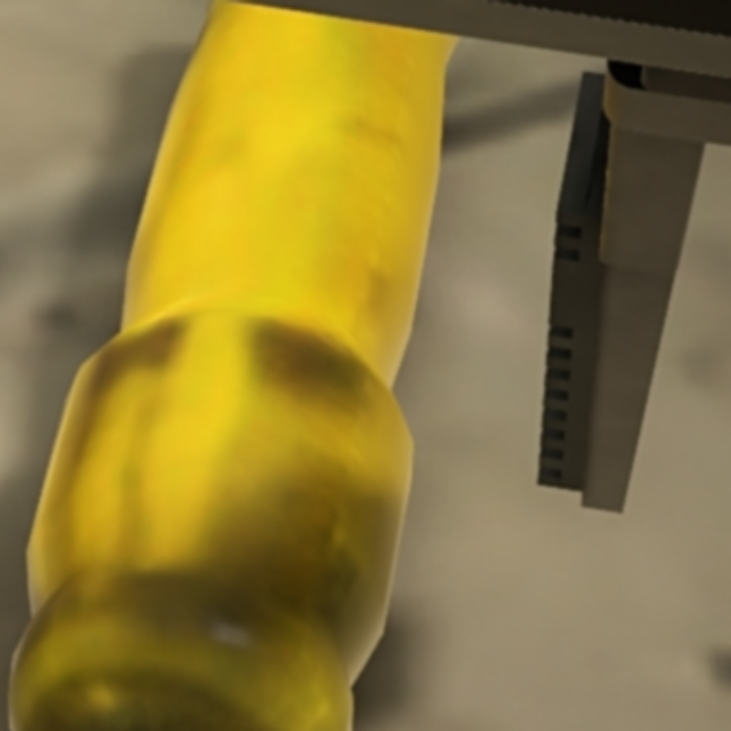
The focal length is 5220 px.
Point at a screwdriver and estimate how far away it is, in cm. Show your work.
Location: (153, 656)
Edges: (66, 399), (411, 462)
Apparent size = √((411 - 66)² + (462 - 399)²) = 351 px
True size ≈ 3.1 cm
Depth = focal length · true size / apparent size = 5220 · 3.1 / 351 = 46.1 cm
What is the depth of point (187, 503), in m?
0.439
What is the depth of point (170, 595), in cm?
43.3
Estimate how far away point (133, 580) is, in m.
0.435
